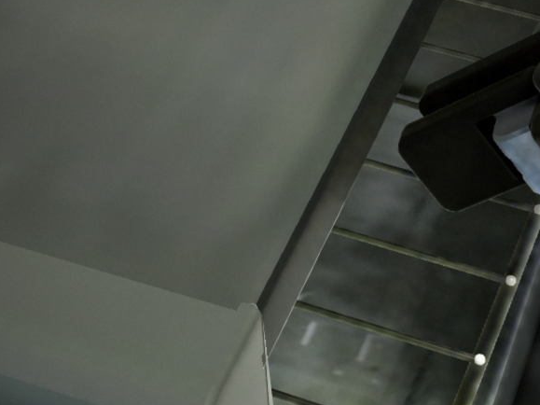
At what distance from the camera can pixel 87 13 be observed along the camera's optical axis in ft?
0.591

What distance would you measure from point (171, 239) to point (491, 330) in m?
0.165

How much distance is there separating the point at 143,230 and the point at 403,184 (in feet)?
0.932

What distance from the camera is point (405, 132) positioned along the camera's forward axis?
326mm

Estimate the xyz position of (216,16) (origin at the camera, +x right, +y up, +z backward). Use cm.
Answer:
(-0.6, 2.2, -18.0)

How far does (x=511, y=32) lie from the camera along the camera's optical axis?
0.434m

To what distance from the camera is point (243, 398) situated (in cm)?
14.5

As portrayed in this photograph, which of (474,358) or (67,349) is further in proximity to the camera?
(474,358)

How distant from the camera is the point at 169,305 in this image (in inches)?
5.73

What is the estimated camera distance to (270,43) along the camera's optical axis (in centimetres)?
17.7

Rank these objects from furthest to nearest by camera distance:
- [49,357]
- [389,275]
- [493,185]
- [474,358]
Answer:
[389,275]
[493,185]
[474,358]
[49,357]

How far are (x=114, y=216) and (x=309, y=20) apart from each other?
40 millimetres

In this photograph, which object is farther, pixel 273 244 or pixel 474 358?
pixel 474 358

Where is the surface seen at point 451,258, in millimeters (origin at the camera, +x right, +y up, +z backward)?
(49, -15, -410)

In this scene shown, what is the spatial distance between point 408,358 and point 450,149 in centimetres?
8.0

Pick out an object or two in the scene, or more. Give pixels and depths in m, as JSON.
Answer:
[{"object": "toaster oven rack", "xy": [497, 316], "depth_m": 0.310}]

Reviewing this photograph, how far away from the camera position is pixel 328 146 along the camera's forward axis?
16.3cm

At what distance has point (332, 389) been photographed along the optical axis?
375mm
